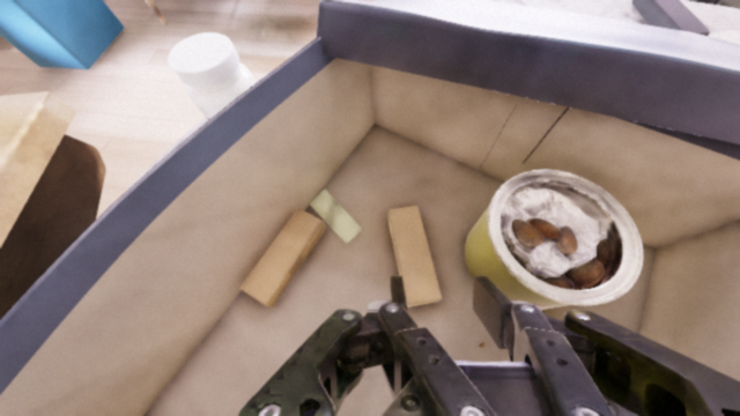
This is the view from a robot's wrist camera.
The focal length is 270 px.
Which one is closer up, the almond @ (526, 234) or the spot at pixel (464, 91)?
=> The almond @ (526, 234) is in front.
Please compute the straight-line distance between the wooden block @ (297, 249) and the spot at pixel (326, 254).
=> Somewhere around 25 mm.
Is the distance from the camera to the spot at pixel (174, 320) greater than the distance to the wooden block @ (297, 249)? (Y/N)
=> N
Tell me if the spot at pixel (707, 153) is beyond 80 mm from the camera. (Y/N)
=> Y
